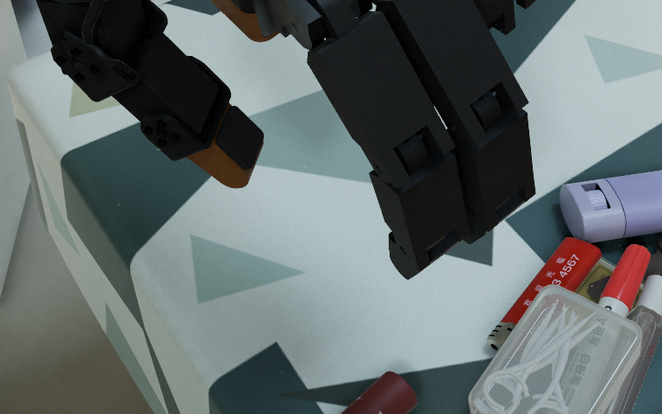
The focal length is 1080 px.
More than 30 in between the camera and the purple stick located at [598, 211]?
no
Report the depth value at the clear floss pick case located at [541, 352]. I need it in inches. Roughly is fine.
21 in
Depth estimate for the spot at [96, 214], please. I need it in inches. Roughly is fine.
25 in
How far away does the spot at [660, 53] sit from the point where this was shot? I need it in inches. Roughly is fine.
28 in
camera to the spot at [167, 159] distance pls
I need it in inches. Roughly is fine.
26 in
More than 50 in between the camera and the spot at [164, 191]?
no
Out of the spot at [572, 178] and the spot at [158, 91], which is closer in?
the spot at [158, 91]
